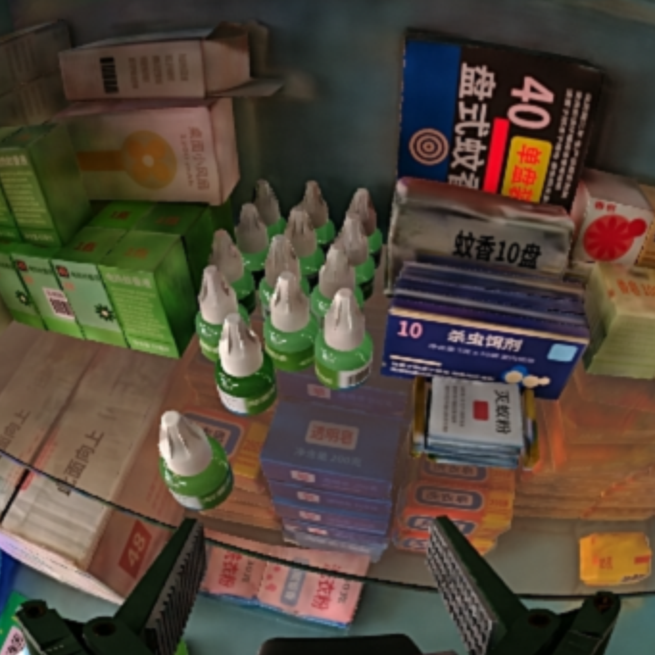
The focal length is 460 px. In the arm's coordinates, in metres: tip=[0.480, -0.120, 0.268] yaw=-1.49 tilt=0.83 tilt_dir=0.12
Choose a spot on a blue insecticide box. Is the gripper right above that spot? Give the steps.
Blue insecticide box: pixel (419, 340)
Going straight down, the gripper lands at: (321, 627)
Offset right in the image ≈ 0.069 m
Offset up in the image ≈ 0.135 m
Image right, in the arm's axes = (cos(yaw), sin(yaw)) = (cos(-1.49), sin(-1.49)) = (0.081, -0.997)
Image up, in the arm's axes = (-sin(yaw), cos(yaw)) = (0.997, 0.081)
Move = offset right * image right + offset up * image up = 0.069 * (0.081, -0.997) + 0.135 * (0.997, 0.081) = (0.140, -0.058) m
Goal = tip + move = (0.480, -0.120) + (0.140, -0.058) = (0.620, -0.178) m
Length of the move = sqrt(0.140^2 + (-0.058)^2) = 0.152 m
Lined up (within 0.02 m)? 0.152 >= 0.02, so no
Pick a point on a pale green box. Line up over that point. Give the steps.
Pale green box: pixel (619, 308)
Going straight down, the gripper lands at: (321, 627)
Offset right in the image ≈ 0.217 m
Offset up in the image ≈ 0.132 m
Image right, in the arm's axes = (cos(yaw), sin(yaw)) = (cos(-1.49), sin(-1.49)) = (0.081, -0.997)
Image up, in the arm's axes = (-sin(yaw), cos(yaw)) = (0.997, 0.081)
Move = offset right * image right + offset up * image up = 0.217 * (0.081, -0.997) + 0.132 * (0.997, 0.081) = (0.149, -0.206) m
Goal = tip + move = (0.480, -0.120) + (0.149, -0.206) = (0.629, -0.326) m
Length of the move = sqrt(0.149^2 + (-0.206)^2) = 0.254 m
Lined up before moving (within 0.02 m)? 0.254 >= 0.02, so no
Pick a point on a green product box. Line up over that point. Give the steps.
Green product box: pixel (35, 150)
Going straight down, the gripper lands at: (321, 627)
Offset right in the image ≈ -0.187 m
Offset up in the image ≈ 0.201 m
Image right, in the arm's axes = (cos(yaw), sin(yaw)) = (cos(-1.49), sin(-1.49)) = (0.081, -0.997)
Image up, in the arm's axes = (-sin(yaw), cos(yaw)) = (0.997, 0.081)
Move = offset right * image right + offset up * image up = -0.187 * (0.081, -0.997) + 0.201 * (0.997, 0.081) = (0.185, 0.203) m
Goal = tip + move = (0.480, -0.120) + (0.185, 0.203) = (0.665, 0.083) m
Length of the move = sqrt(0.185^2 + 0.203^2) = 0.275 m
Lined up before moving (within 0.02 m)? 0.275 >= 0.02, so no
